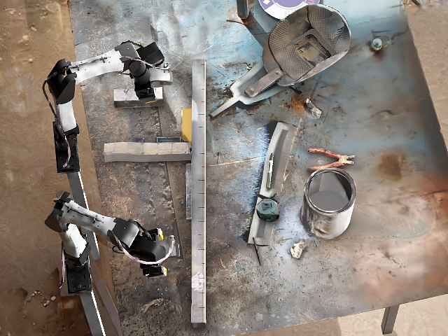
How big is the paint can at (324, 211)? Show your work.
Real size ≈ 25.6 cm
Edge pixels: (318, 237), (336, 167)
Size in pixels = √((336 − 318)² + (237 − 167)²) = 72 px
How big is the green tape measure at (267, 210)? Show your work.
Real size ≈ 8.1 cm
Edge pixels: (267, 198), (267, 221)
Size in pixels = 221 − 198 = 23 px
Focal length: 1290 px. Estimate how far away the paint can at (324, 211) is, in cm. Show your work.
Depth = focal length × real size ÷ size in pixels = 1290 × 25.6 ÷ 72 = 458.7 cm
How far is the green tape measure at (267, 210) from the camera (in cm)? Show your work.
Depth = focal length × real size ÷ size in pixels = 1290 × 8.1 ÷ 23 = 454.3 cm
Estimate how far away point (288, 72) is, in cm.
471.3
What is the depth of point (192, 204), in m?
4.435
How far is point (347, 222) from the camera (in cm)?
438.4
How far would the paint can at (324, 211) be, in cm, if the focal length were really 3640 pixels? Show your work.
Depth = focal length × real size ÷ size in pixels = 3640 × 25.6 ÷ 72 = 1294.2 cm
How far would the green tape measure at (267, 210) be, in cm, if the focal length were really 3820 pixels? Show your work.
Depth = focal length × real size ÷ size in pixels = 3820 × 8.1 ÷ 23 = 1345.3 cm
